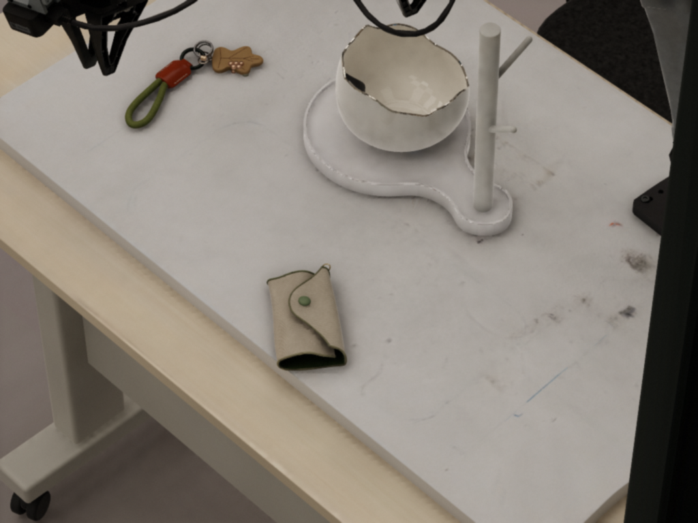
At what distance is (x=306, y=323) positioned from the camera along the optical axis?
2396 mm

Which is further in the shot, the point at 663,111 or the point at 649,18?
the point at 663,111

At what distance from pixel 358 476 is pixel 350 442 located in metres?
0.040

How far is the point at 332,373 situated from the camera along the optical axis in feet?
7.849

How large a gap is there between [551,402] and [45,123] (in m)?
0.620

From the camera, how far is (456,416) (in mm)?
2359

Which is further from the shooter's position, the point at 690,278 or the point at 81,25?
the point at 81,25

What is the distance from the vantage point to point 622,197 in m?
2.543

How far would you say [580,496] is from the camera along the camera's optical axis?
2.298 meters

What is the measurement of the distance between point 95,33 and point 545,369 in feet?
1.736

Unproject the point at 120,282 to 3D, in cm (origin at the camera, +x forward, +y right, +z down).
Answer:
(249.3, -22.4, 2.1)

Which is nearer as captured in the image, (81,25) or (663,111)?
(81,25)

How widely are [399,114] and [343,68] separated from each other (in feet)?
0.256

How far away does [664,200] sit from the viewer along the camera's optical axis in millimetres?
2525

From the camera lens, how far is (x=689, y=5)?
2248mm

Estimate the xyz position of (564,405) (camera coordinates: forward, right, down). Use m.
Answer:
(2.367, 0.201, 0.134)

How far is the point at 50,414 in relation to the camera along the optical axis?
10.389 ft
